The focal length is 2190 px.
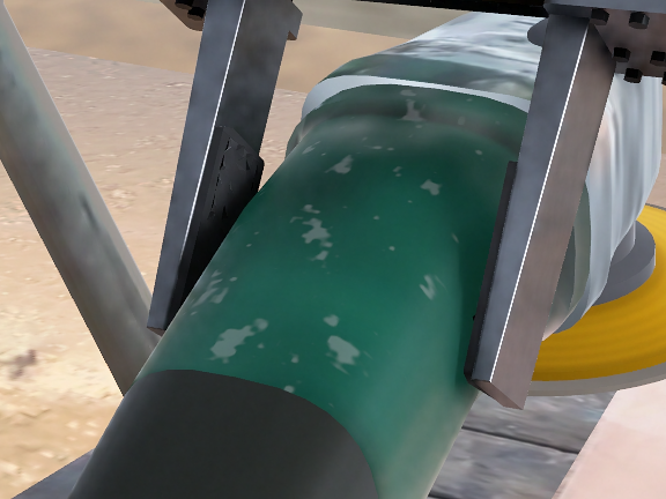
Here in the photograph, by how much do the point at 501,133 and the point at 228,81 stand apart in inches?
2.28

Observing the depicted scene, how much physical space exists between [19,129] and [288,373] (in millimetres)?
625

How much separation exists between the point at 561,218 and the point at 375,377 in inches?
2.73

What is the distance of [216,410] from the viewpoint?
372 millimetres

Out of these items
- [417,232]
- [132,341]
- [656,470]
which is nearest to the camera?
[417,232]

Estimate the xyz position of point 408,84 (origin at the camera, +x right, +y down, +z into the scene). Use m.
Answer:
(0.016, -0.036, 0.475)

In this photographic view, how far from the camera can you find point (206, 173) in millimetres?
450

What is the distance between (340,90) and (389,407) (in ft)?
0.379

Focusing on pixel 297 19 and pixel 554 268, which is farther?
pixel 297 19

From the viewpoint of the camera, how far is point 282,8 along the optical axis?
18.75 inches

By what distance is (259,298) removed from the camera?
0.404m

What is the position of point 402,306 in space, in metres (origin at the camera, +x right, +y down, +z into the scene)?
(0.013, 0.011, 0.407)

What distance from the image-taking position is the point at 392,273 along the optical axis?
1.355 ft

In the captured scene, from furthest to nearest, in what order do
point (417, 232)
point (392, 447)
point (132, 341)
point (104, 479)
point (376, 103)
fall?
point (132, 341) > point (376, 103) > point (417, 232) > point (392, 447) > point (104, 479)

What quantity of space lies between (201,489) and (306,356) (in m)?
0.041

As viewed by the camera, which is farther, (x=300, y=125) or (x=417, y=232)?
(x=300, y=125)

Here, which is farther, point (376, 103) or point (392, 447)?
point (376, 103)

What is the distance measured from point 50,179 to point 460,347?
0.594 metres

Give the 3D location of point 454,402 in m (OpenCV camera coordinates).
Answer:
(0.023, 0.029, 0.421)

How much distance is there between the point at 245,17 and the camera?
45.9 centimetres

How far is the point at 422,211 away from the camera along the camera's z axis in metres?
0.433

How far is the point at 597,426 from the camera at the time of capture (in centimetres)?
61.6

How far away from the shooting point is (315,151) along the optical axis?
1.502 feet
